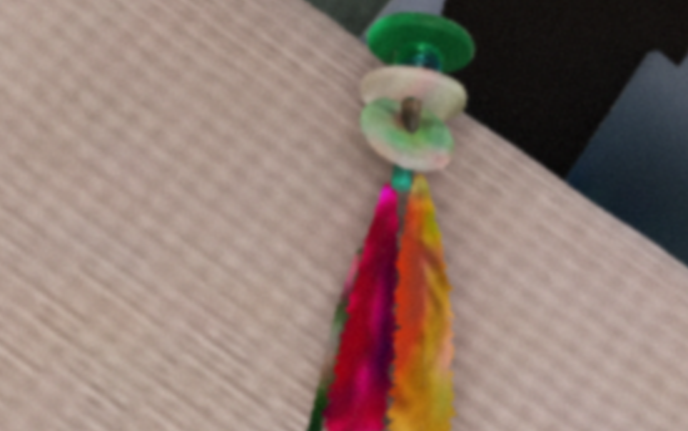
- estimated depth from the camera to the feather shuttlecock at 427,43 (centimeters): 71.6
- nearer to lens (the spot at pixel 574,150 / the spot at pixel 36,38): spot at pixel 36,38
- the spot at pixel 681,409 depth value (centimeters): 70.1
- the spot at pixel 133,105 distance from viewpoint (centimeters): 72.9
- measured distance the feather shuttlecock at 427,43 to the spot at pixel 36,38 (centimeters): 14.9
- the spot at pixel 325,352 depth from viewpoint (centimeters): 69.5
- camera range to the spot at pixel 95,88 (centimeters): 73.0
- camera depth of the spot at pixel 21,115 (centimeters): 72.4
